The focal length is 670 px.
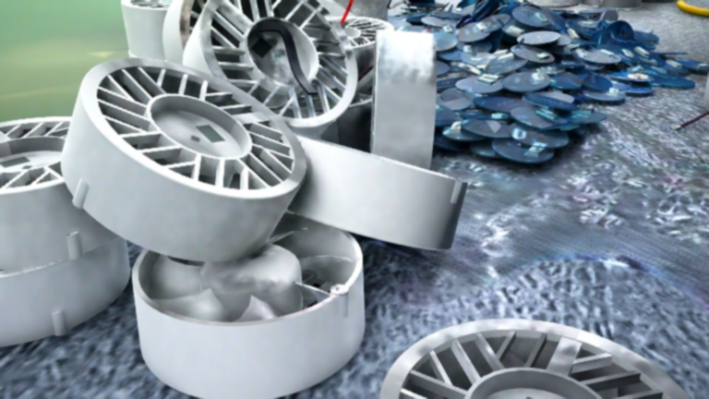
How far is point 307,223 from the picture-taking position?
247 mm

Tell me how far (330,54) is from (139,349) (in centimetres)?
15.7

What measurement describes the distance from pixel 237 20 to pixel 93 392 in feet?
0.532

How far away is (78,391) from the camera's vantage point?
20.1 centimetres

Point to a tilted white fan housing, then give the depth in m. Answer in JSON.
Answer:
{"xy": [402, 66], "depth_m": 0.294}

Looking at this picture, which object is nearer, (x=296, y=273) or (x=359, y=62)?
(x=296, y=273)

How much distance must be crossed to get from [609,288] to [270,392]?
0.443 feet

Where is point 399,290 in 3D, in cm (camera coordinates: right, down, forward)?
(1.7, 3.4, 24.9)

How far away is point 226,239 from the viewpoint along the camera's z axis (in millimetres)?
202

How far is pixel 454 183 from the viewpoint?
0.241 m

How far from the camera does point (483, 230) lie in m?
0.293

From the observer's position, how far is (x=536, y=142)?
1.186 feet

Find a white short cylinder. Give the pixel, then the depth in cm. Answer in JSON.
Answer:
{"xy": [119, 148], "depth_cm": 18.4}

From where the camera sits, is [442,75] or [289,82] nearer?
[289,82]

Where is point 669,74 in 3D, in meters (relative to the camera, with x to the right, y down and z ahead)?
(0.247, -0.098, 0.522)

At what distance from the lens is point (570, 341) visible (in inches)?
7.08

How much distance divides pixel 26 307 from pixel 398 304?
125 mm

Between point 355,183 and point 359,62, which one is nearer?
point 355,183

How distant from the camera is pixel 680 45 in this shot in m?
0.629
